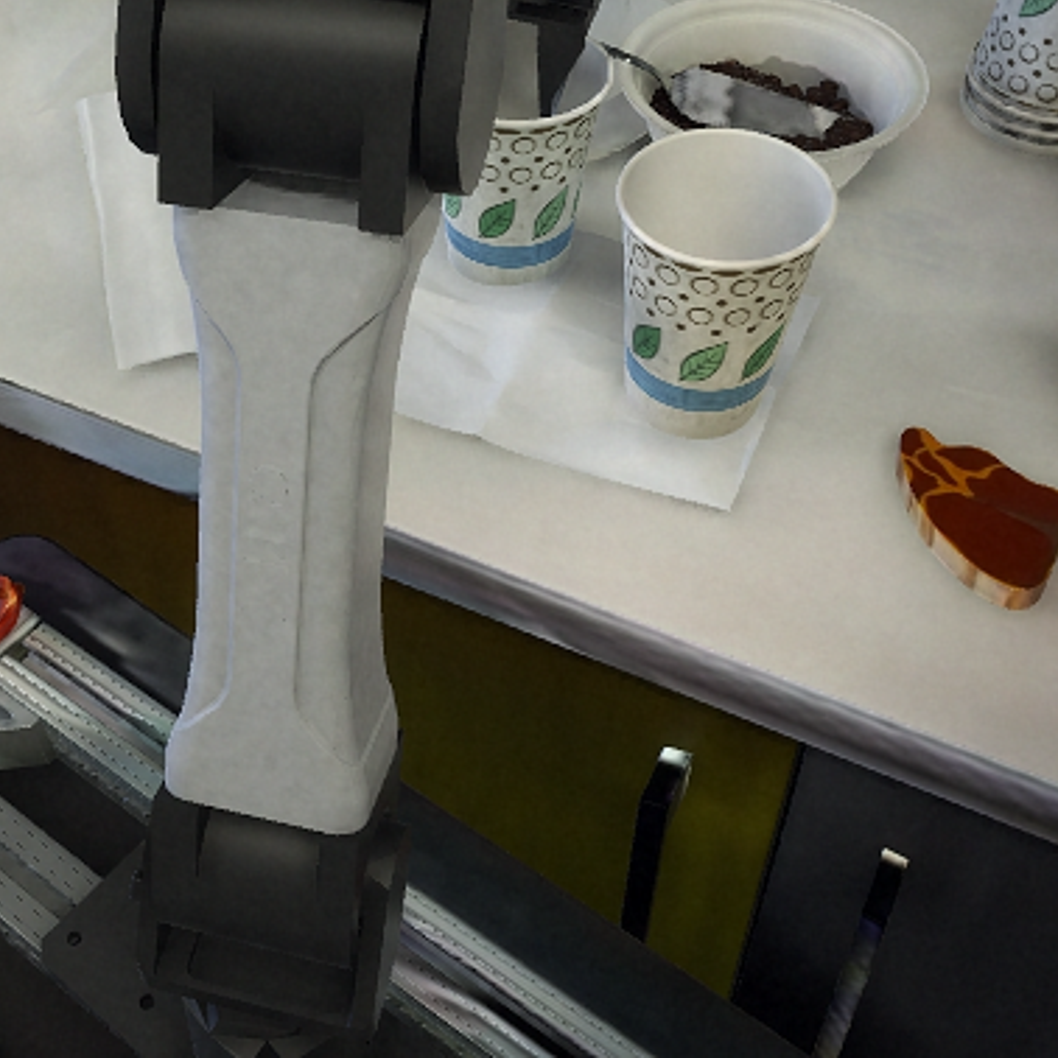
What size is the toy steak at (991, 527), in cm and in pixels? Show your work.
True size ~ 7.0 cm
Edges: (898, 483), (1057, 559)
Apparent size = sqrt((1057 - 898)**2 + (559 - 483)**2) = 176 px
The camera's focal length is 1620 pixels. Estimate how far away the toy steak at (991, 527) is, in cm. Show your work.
Distance from the camera = focal length * true size / apparent size = 1620 * 7.0 / 176 = 64.4 cm
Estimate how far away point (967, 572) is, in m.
0.660
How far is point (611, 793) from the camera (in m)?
0.772
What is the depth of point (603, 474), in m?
0.717
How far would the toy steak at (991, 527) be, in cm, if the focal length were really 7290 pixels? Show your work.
Distance from the camera = focal length * true size / apparent size = 7290 * 7.0 / 176 = 289.9 cm
